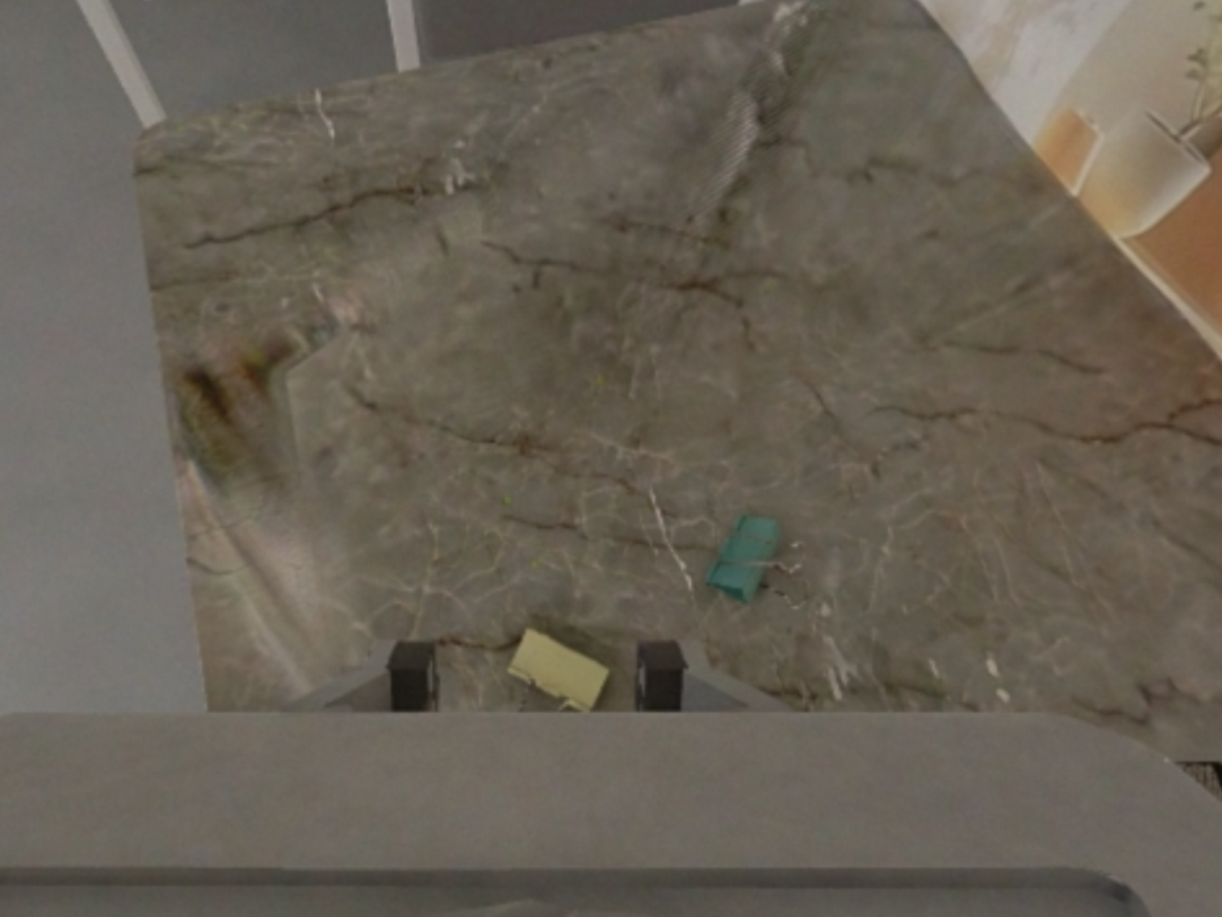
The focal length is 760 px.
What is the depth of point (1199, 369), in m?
0.52
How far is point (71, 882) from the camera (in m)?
0.10
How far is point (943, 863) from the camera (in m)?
0.10
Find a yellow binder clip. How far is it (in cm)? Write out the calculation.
Pixel: (586, 682)
Opposite edges: (511, 663), (592, 703)
Apparent size = sqrt((592 - 511)^2 + (703 - 663)^2) = 90 px
Physical size ≈ 4.9 cm
Distance = focal length * physical size / apparent size = 760 * 4.9 / 90 = 41.4 cm
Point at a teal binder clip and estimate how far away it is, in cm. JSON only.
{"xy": [765, 534], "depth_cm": 44.2}
